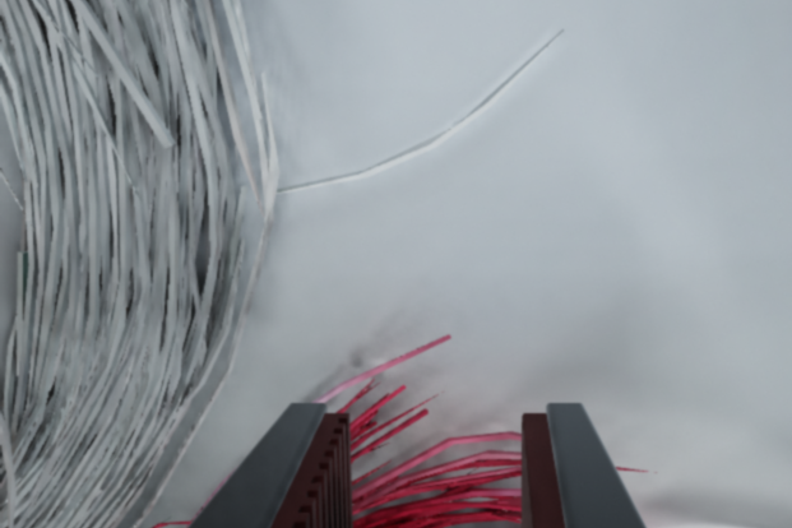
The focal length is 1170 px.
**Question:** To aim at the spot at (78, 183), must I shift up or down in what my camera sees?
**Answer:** Looks like up.

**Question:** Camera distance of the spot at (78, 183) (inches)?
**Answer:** The spot at (78, 183) sits about 8 inches away.

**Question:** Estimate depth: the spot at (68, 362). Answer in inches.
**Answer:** Around 9 inches.

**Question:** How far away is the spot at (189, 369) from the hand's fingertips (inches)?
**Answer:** The gap is 4 inches.

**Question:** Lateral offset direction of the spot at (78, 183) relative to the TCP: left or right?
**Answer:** Should be left.

